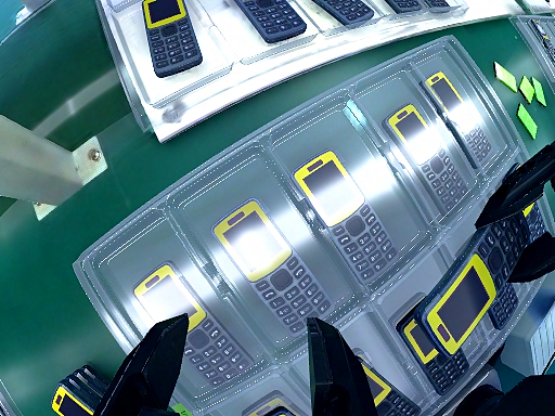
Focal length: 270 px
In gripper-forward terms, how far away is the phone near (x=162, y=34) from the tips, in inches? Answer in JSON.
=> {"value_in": 5.7}
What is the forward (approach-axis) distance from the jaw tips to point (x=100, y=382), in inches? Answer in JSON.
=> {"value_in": 1.2}
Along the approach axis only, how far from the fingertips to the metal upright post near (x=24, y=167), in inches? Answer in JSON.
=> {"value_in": 1.2}
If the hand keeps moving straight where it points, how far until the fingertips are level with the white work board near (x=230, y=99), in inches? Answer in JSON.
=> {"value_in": 5.5}
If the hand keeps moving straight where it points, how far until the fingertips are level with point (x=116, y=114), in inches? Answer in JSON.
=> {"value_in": 5.6}
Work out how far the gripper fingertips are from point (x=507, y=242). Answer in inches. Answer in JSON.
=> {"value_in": 7.1}
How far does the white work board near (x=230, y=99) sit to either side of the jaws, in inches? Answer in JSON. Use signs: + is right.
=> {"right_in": -1.1}
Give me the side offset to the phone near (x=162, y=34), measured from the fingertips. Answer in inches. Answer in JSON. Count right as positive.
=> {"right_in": -3.9}
